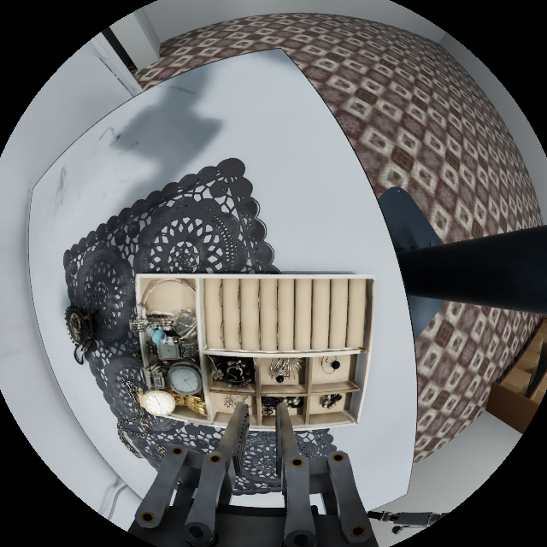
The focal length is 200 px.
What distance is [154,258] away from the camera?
191 millimetres

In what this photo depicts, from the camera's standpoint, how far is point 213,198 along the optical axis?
190mm

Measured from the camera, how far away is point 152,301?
0.186 meters

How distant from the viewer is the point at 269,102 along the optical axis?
0.192 m

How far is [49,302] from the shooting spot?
19.4cm

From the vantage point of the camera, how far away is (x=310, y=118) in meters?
0.191

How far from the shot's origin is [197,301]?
0.165m

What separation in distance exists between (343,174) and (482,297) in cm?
37.9

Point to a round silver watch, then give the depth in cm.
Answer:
(190, 374), 17.1 cm

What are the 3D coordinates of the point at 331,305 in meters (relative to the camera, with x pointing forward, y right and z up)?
(0.172, 0.050, -0.028)

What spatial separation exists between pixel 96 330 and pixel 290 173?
1.007 ft

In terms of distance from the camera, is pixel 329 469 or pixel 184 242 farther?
pixel 184 242

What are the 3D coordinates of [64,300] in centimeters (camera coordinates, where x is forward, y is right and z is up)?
(19.3, -31.9, -4.1)

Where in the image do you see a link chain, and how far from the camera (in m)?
(135, 403), 0.186 m

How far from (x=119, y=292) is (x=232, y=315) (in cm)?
14.6

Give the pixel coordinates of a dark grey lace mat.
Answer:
(96,255)

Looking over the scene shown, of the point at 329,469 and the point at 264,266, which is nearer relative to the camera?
the point at 329,469

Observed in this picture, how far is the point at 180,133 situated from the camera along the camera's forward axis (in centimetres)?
19.3

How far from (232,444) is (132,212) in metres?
0.241

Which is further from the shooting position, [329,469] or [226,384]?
[226,384]
